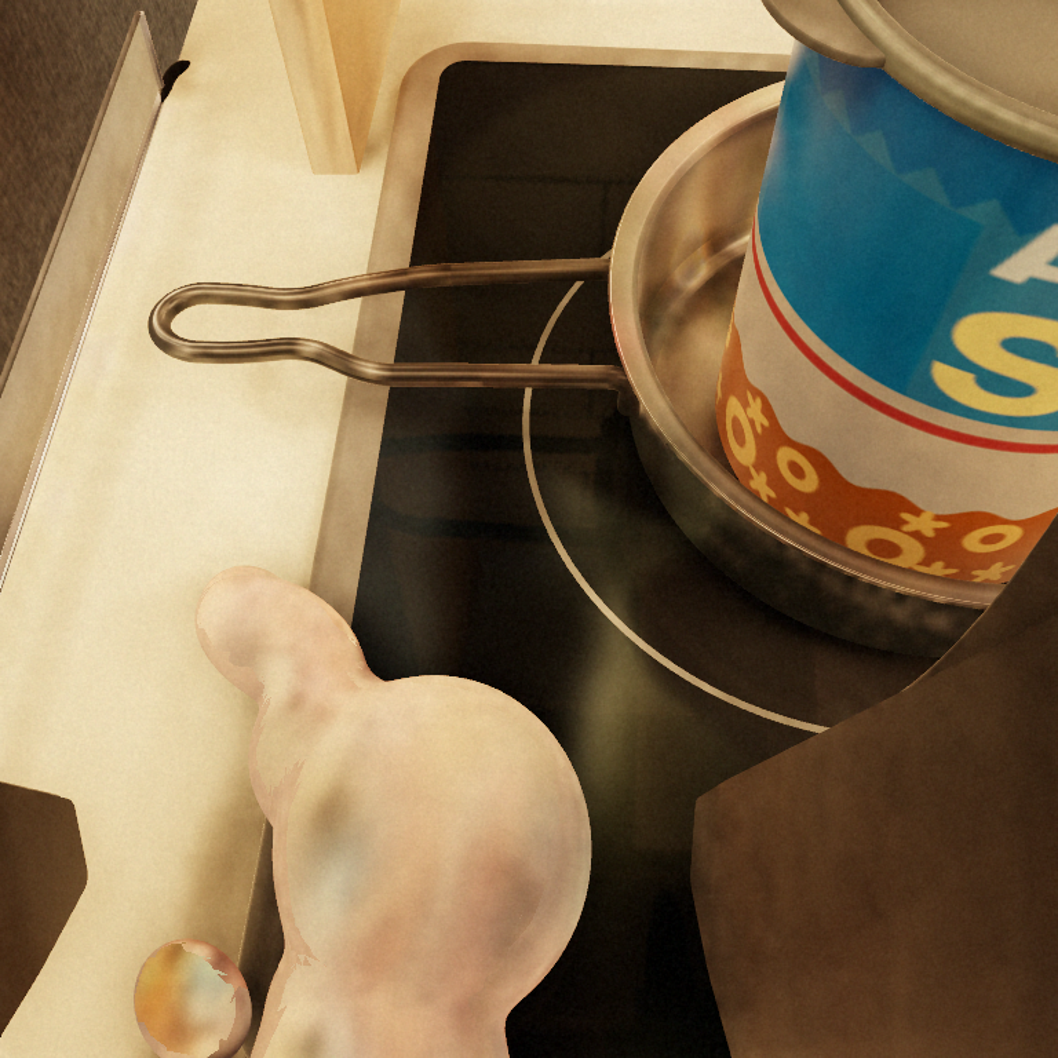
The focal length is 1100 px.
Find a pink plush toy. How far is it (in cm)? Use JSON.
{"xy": [422, 938], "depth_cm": 11.3}
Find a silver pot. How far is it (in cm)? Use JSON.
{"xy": [663, 340], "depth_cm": 18.5}
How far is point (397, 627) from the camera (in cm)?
16.0
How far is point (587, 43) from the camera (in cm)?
23.1
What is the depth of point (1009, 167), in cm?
9.8
